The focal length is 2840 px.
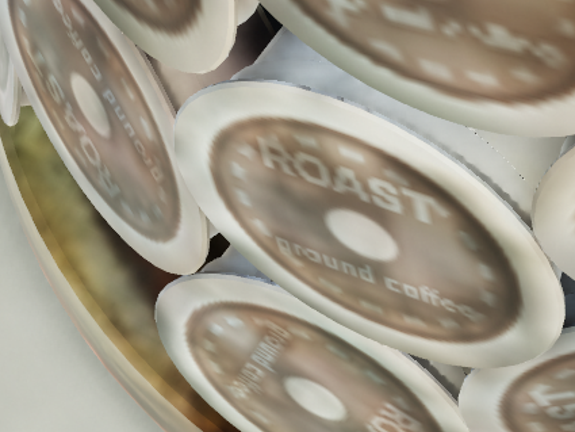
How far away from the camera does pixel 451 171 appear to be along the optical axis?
0.305 metres

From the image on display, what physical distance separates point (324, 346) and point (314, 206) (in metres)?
0.047

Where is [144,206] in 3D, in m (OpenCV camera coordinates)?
(-0.018, -0.001, 0.365)

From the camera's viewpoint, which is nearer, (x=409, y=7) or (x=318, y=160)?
(x=409, y=7)

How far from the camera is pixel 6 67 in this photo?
399mm

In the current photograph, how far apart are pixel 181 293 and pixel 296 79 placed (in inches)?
2.83

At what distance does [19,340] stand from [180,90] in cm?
10.6

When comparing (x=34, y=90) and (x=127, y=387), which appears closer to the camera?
(x=34, y=90)

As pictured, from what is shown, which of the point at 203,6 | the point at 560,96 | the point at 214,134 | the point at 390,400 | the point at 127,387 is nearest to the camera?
the point at 560,96

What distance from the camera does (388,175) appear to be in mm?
312

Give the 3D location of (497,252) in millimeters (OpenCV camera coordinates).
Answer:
(23, 4, 314)

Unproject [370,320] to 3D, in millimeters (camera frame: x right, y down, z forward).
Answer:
(10, 13, 343)

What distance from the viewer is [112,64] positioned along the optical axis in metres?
0.348

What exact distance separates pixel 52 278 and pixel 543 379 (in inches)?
4.38

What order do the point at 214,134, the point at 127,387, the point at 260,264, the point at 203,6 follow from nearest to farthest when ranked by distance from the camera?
1. the point at 203,6
2. the point at 214,134
3. the point at 260,264
4. the point at 127,387

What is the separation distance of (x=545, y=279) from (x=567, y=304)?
2.6cm

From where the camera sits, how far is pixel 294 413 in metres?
0.390

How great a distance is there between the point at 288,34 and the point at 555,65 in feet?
0.194

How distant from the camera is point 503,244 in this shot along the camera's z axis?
1.023 feet

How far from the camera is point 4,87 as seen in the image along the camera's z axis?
0.404 metres

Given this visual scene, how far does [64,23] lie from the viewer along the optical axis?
13.99 inches

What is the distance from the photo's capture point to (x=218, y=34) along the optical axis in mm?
300

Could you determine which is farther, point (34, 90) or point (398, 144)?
point (34, 90)
